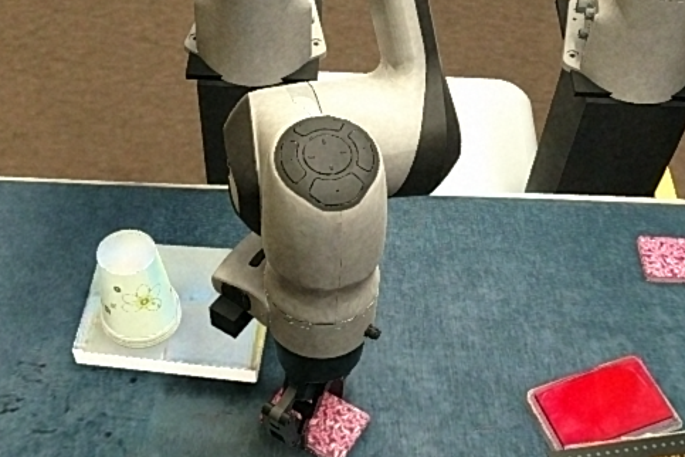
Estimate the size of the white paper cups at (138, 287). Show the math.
Actual size ≈ 10.8 cm
Endpoints: (135, 230), (141, 340)
Size in pixels = √((141 - 135)² + (340 - 230)²) = 110 px
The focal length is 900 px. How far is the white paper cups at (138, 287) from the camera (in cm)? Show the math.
Depth = focal length · actual size / size in pixels = 900 · 10.8 / 110 = 88.4 cm
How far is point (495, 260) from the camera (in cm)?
98.7
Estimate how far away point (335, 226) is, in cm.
57.6
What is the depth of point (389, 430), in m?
0.859
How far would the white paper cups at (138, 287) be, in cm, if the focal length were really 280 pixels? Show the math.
Depth = focal length · actual size / size in pixels = 280 · 10.8 / 110 = 27.5 cm
